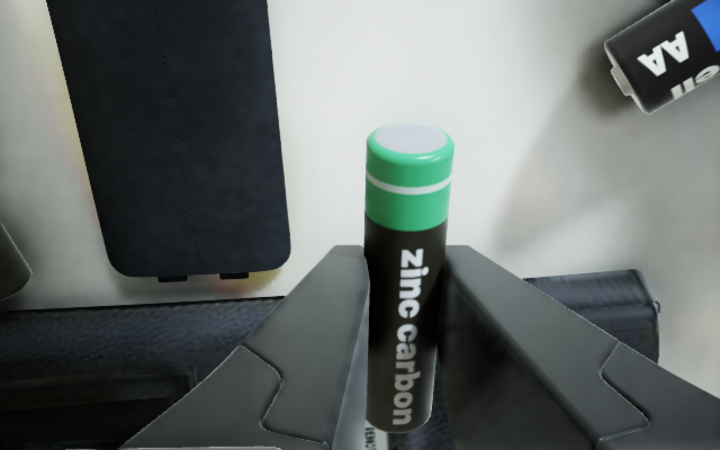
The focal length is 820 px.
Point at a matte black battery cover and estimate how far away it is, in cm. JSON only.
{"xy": [181, 81], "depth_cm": 13.7}
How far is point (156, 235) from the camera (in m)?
0.153
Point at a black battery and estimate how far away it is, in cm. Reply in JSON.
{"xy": [402, 390], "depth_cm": 10.9}
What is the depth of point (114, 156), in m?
0.144
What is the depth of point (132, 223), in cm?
15.1
